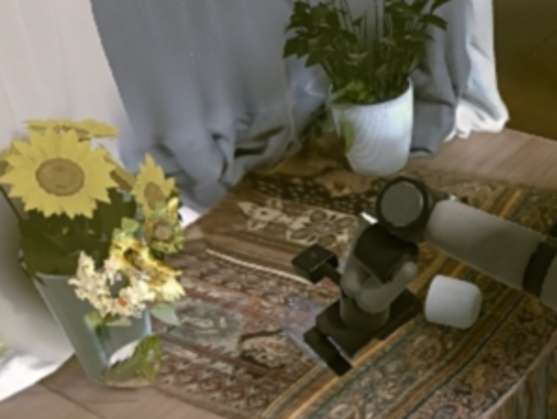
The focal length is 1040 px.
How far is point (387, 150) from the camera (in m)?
1.860
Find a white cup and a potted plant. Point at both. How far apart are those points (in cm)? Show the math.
White cup: at (462, 302), depth ≈ 149.7 cm
Potted plant: at (384, 146), depth ≈ 185.1 cm
Difference in the image plane ≈ 30.4 cm
Depth difference = 185.1 - 149.7 = 35.4 cm
Total distance = √(difference in the image plane² + depth difference²) = √(30.4² + 35.4²) = 46.7 cm
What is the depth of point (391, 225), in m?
1.087
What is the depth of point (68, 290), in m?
1.359
